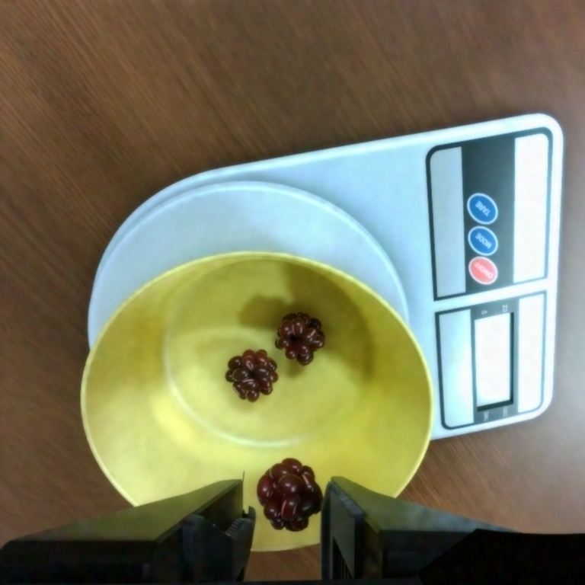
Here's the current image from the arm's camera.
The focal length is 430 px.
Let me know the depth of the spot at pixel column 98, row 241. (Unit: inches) 8.4 in
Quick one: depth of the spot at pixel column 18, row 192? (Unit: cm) 20.5 cm
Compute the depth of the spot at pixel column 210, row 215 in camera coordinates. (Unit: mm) 171 mm
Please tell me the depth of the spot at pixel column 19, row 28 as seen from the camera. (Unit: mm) 182 mm
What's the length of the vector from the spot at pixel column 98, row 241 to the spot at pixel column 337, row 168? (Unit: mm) 122 mm
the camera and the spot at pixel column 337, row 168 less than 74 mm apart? No
